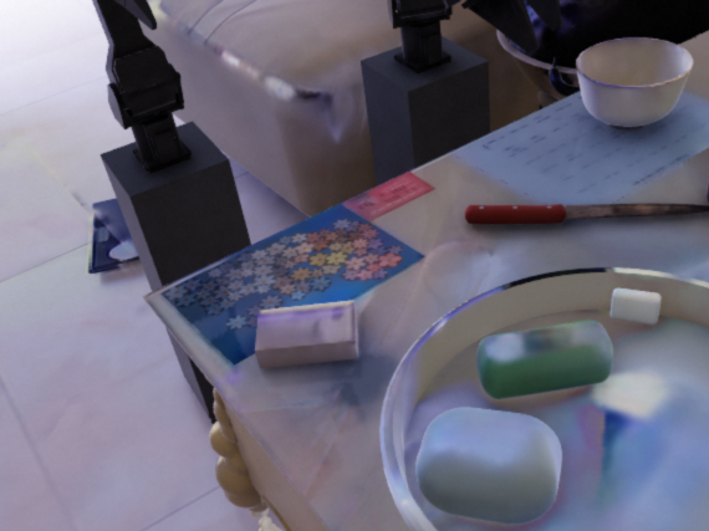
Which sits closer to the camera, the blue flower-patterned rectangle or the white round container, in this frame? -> The blue flower-patterned rectangle
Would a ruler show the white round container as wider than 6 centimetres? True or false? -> True
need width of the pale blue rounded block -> 8.8 centimetres
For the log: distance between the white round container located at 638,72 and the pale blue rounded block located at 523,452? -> 69.0 centimetres
